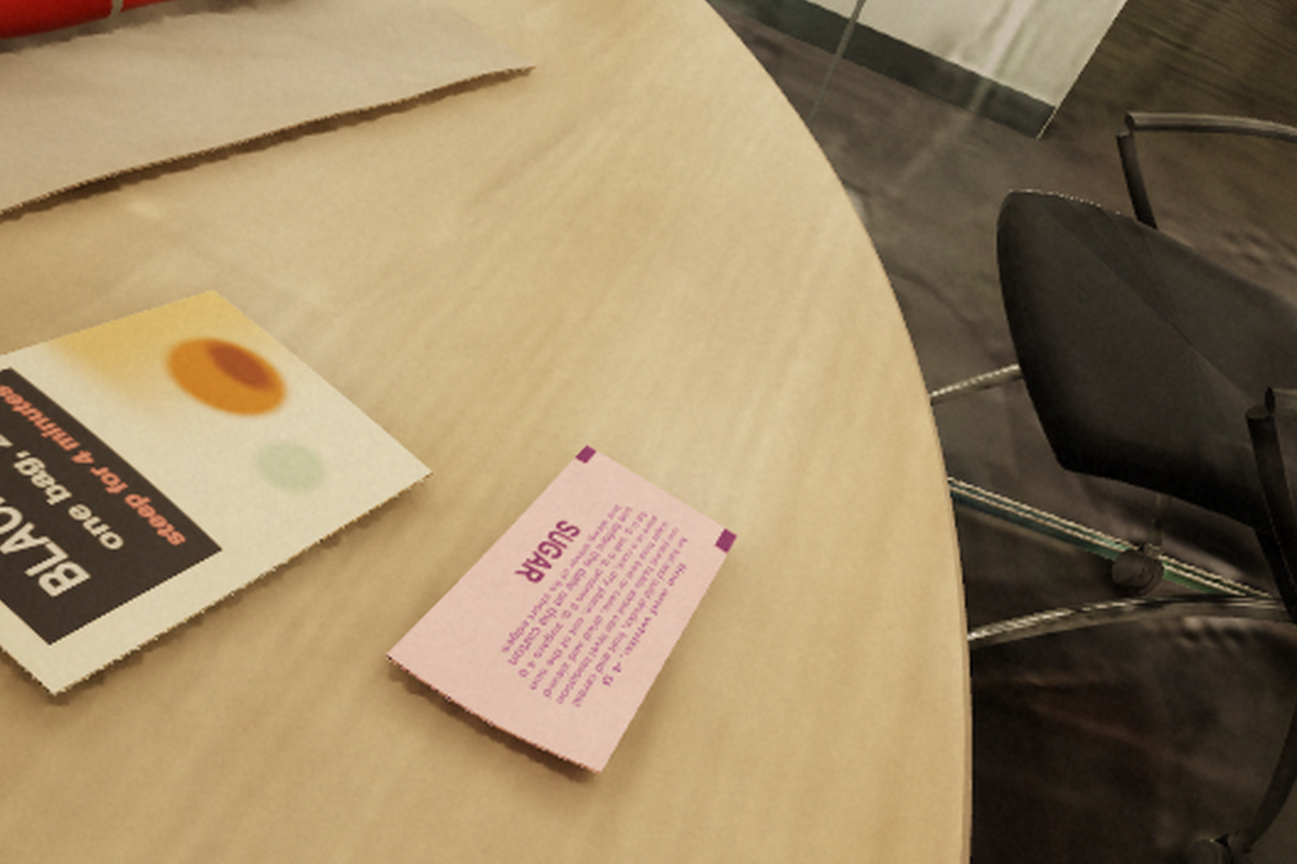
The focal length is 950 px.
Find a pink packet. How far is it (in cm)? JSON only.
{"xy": [594, 594], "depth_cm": 15.5}
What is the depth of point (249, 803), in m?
0.122
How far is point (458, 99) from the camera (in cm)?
25.7
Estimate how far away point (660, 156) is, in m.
0.273
